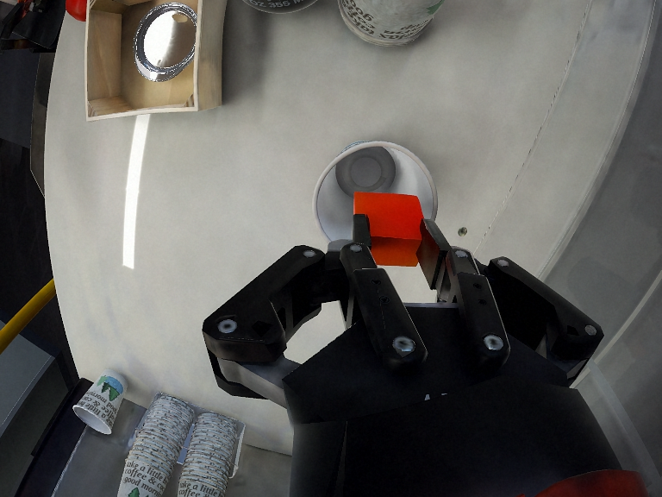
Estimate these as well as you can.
### Estimate the straight-line distance from the gripper tips to the round lid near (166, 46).
A) 95 millimetres
B) 288 millimetres
C) 165 millimetres
B

